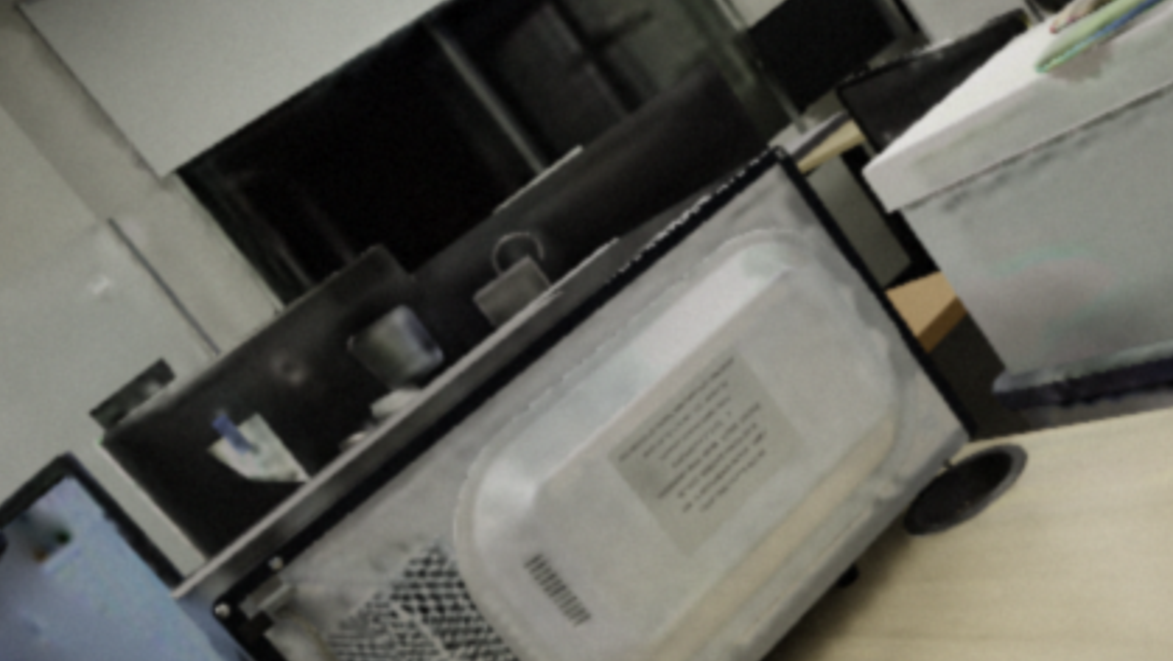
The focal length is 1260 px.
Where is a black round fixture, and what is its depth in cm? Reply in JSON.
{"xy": [986, 463], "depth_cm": 87.1}
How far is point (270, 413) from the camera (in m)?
1.244
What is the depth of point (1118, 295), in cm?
99.9
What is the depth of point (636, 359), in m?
0.733
